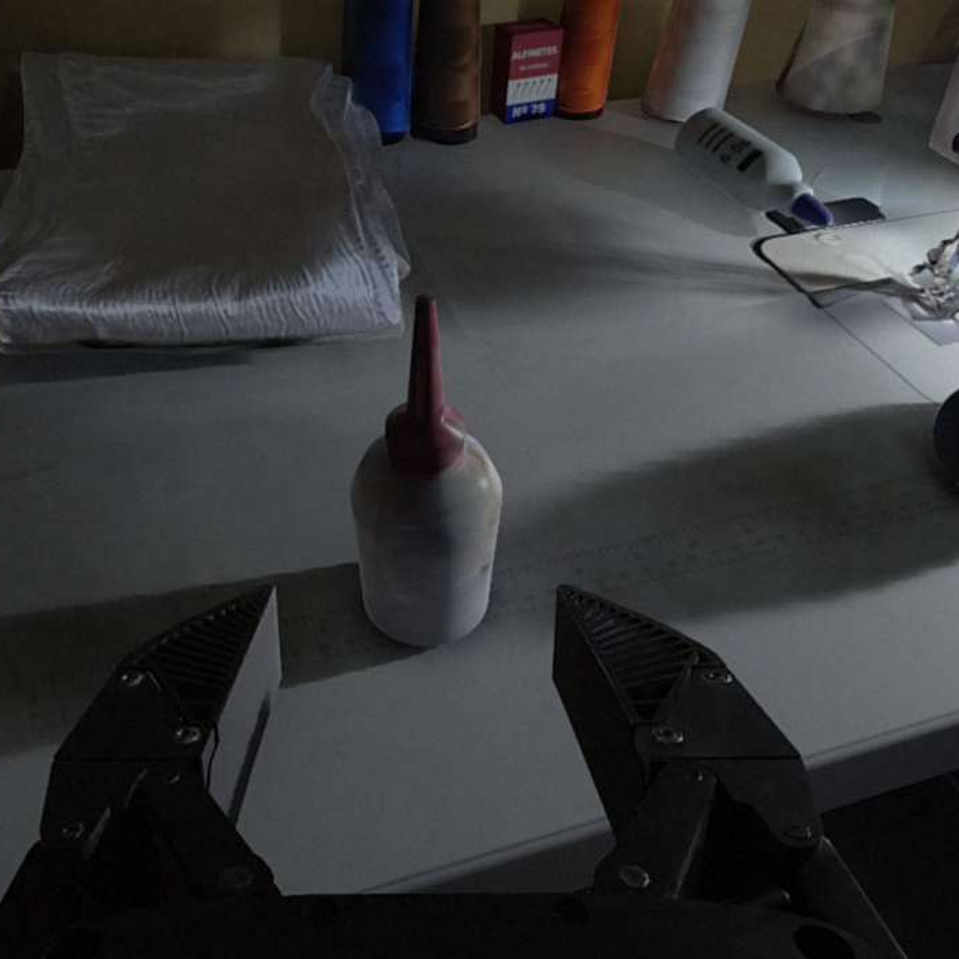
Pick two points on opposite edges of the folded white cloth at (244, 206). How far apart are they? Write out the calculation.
Real size ≈ 22.8 cm
Edge pixels: (2, 202), (395, 210)
Size in pixels = √((395 − 2)² + (210 − 202)²) = 393 px
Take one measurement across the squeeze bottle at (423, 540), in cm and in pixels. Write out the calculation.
Real size ≈ 4.5 cm
Edge pixels: (356, 540), (496, 540)
Size in pixels = 496 − 356 = 140 px
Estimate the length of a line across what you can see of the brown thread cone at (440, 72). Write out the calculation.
Real size ≈ 4.7 cm
Edge pixels: (413, 72), (479, 73)
Size in pixels = √((479 − 413)² + (73 − 72)²) = 66 px
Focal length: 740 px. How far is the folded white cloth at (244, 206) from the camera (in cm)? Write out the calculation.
Distance from the camera = focal length × real size / size in pixels = 740 × 22.8 / 393 = 42.9 cm
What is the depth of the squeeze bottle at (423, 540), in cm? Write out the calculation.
Distance from the camera = focal length × real size / size in pixels = 740 × 4.5 / 140 = 23.8 cm
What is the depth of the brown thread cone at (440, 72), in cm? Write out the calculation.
Distance from the camera = focal length × real size / size in pixels = 740 × 4.7 / 66 = 52.7 cm
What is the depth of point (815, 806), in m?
0.106
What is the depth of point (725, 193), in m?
0.494
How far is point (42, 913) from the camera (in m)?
0.096
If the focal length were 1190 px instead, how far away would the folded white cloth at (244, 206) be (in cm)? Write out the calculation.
Distance from the camera = focal length × real size / size in pixels = 1190 × 22.8 / 393 = 69.0 cm
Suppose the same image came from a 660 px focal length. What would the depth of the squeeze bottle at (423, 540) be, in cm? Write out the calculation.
Distance from the camera = focal length × real size / size in pixels = 660 × 4.5 / 140 = 21.2 cm
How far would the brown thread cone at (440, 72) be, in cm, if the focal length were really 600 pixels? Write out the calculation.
Distance from the camera = focal length × real size / size in pixels = 600 × 4.7 / 66 = 42.7 cm
